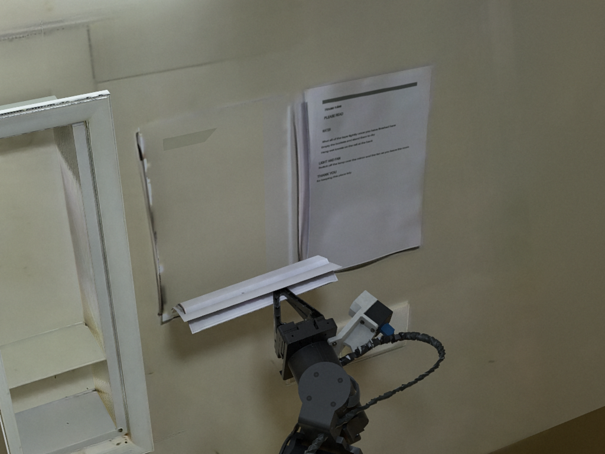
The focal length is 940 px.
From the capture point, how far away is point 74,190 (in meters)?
1.08

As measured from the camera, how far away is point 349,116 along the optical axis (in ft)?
4.18

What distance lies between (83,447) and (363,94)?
0.59 metres

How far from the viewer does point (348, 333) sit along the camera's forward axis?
3.705ft

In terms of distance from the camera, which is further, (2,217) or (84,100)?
(2,217)

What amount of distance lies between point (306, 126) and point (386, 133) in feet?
0.42

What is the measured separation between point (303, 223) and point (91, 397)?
37.6cm

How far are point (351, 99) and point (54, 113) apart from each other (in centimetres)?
44.1

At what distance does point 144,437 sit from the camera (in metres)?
1.23

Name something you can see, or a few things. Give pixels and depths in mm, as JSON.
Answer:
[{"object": "paper sheet", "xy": [345, 191], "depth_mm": 1330}]

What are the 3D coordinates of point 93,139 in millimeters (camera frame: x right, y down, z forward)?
(-222, -93, 1000)

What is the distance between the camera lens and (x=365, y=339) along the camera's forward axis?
1.14 meters

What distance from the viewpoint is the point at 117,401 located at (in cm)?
120.9

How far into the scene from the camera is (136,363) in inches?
45.78

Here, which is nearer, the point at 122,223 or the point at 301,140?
the point at 122,223

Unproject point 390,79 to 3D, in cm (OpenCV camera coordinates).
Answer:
(11.9, -20.0, 127.8)

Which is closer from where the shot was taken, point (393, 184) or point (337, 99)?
point (337, 99)

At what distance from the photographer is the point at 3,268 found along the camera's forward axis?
3.762 feet
